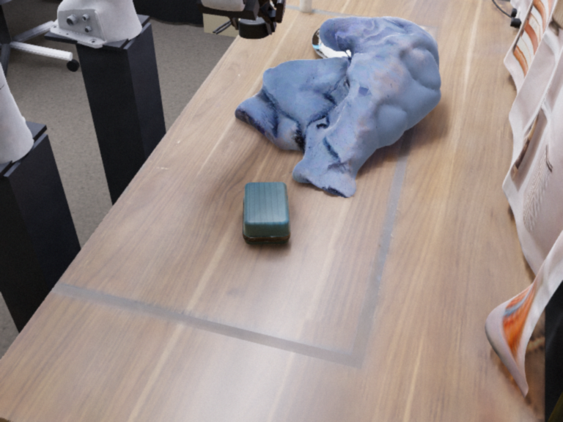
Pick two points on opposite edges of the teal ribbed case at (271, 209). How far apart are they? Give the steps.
Real size ≈ 7.5 cm
Edges: (243, 209), (288, 209)
Size in pixels = 288 − 243 = 45 px
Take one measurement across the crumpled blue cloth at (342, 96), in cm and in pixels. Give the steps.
Real size ≈ 34.8 cm
Edges: (293, 149), (412, 22)
Size in pixels = √((412 − 293)² + (149 − 22)²) = 174 px
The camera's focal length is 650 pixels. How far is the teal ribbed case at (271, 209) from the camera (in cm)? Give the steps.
Distance = focal length × real size ÷ size in pixels = 650 × 7.5 ÷ 45 = 108.3 cm
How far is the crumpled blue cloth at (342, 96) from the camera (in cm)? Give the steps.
Distance = focal length × real size ÷ size in pixels = 650 × 34.8 ÷ 174 = 130.0 cm
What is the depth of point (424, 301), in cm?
100.0
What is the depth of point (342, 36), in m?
1.300
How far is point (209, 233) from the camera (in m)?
1.105
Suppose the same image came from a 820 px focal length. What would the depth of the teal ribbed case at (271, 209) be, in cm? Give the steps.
Distance = focal length × real size ÷ size in pixels = 820 × 7.5 ÷ 45 = 136.7 cm
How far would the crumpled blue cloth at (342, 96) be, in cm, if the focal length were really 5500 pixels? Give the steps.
Distance = focal length × real size ÷ size in pixels = 5500 × 34.8 ÷ 174 = 1100.0 cm
